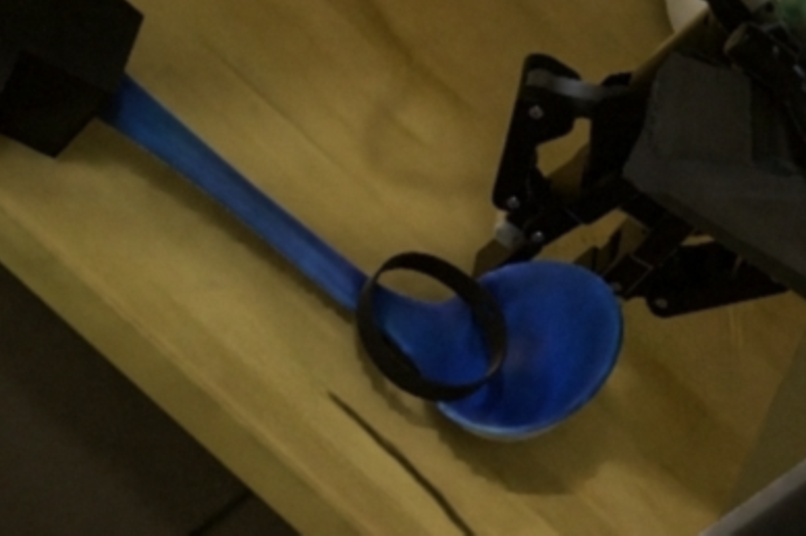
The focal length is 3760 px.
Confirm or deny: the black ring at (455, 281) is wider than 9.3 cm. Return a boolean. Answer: false
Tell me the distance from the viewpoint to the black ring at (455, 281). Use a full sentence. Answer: Looking through the camera, the black ring at (455, 281) is about 141 cm away.
